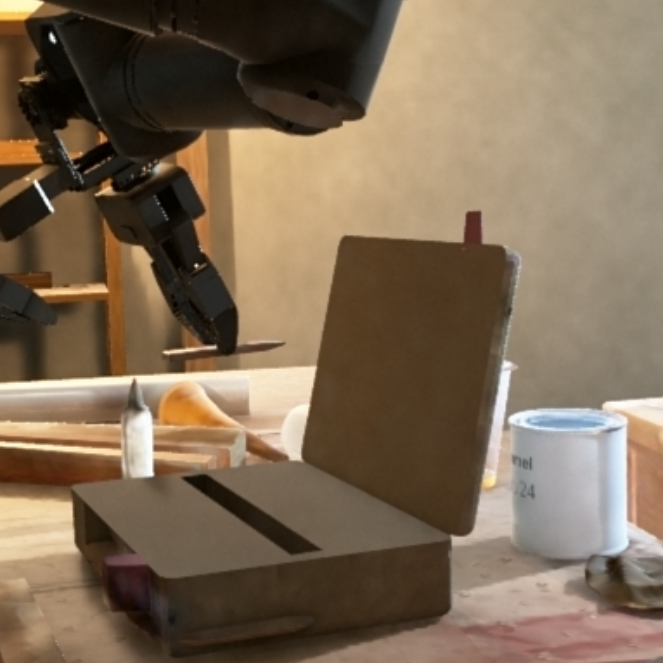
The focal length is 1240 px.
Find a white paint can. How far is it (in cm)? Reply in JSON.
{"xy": [554, 463], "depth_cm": 114.0}
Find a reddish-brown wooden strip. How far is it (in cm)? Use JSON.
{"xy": [40, 461], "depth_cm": 149.9}
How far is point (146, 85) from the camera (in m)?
0.846
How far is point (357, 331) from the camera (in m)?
1.232
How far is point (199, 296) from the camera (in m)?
1.031
